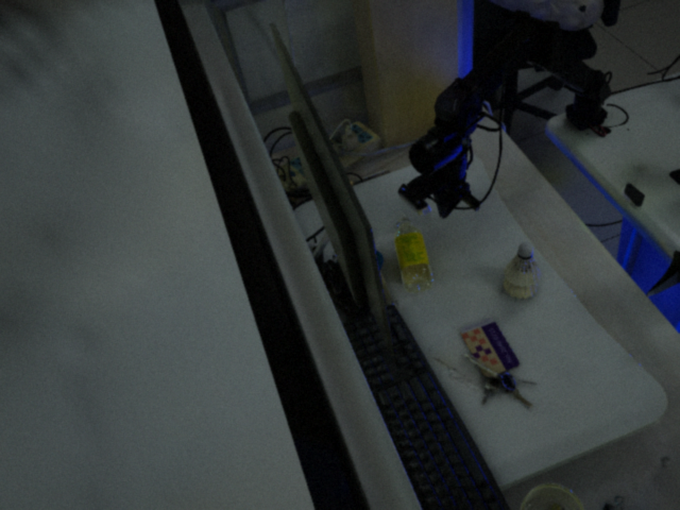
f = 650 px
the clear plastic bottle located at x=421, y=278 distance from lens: 119.7 centimeters
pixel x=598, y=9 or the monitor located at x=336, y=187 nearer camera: the monitor located at x=336, y=187
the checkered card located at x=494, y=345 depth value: 112.2 centimeters
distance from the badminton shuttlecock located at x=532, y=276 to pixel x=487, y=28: 145.4 centimeters
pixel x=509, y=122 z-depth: 253.2 centimeters
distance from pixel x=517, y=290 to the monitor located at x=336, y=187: 41.1 centimeters
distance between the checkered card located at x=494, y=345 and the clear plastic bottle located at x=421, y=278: 17.9 centimeters
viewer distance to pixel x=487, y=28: 231.4 centimeters
